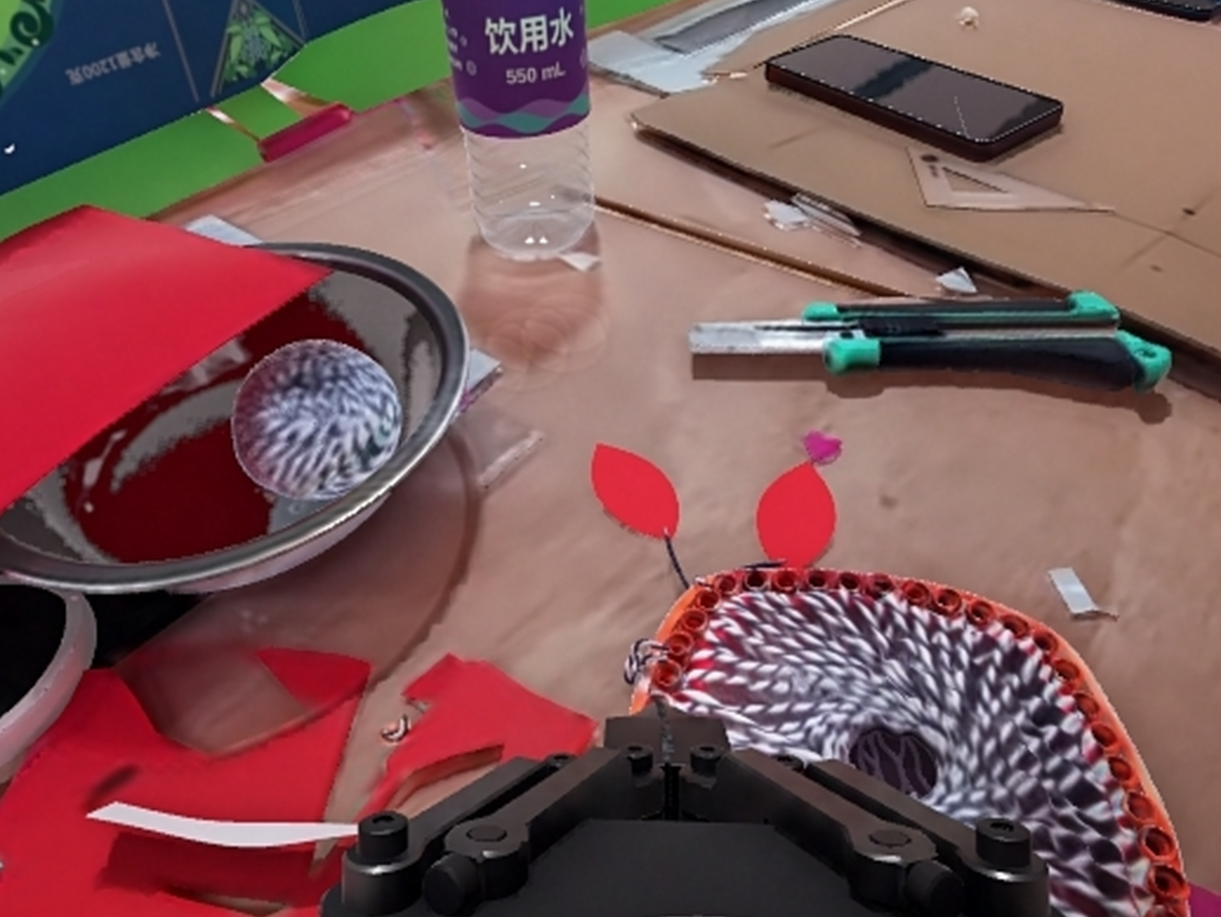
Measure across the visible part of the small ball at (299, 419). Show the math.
True size ≈ 5.3 cm
Opposite edges: (231, 419), (400, 419)
Size in pixels = 400 − 231 = 169 px
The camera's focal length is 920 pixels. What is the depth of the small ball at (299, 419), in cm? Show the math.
Depth = focal length × true size ÷ size in pixels = 920 × 5.3 ÷ 169 = 28.9 cm
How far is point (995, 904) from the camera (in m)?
0.108
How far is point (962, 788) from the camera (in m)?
0.214
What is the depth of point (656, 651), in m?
0.249
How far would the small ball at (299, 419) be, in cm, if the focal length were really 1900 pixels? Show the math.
Depth = focal length × true size ÷ size in pixels = 1900 × 5.3 ÷ 169 = 59.6 cm
